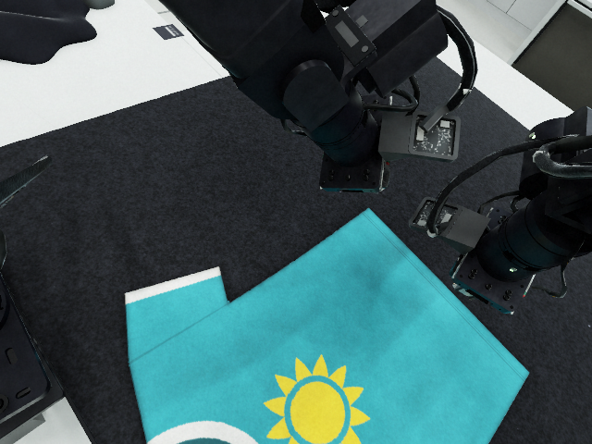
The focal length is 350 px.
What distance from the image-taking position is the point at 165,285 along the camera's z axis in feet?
1.377

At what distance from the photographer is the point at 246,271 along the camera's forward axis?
18.07 inches

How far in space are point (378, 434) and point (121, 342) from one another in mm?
303

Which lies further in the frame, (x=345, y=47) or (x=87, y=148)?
(x=87, y=148)

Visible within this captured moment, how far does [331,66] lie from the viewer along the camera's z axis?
8.42 inches

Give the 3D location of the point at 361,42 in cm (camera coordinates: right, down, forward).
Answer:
(4.4, -12.2, 23.6)

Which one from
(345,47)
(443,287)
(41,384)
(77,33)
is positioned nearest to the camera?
(345,47)

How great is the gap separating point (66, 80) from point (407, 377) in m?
0.691

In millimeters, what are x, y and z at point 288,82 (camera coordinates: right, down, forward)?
(-5, -80, 201)

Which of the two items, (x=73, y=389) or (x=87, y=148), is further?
(x=87, y=148)

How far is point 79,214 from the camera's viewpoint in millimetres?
444

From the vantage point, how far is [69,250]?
0.418m

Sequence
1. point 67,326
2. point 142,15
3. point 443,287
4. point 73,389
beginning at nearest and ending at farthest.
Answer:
1. point 73,389
2. point 67,326
3. point 443,287
4. point 142,15

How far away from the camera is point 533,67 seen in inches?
57.78

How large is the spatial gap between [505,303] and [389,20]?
290 mm

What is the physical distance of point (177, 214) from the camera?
47.8cm

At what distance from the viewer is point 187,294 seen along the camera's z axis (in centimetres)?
42.0

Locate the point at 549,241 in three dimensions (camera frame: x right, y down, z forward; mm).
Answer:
(197, 15, 271)

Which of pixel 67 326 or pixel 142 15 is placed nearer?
pixel 67 326

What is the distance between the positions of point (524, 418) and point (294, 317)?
0.325 metres

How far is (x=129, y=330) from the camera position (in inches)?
15.14

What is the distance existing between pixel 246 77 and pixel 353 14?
0.108 meters
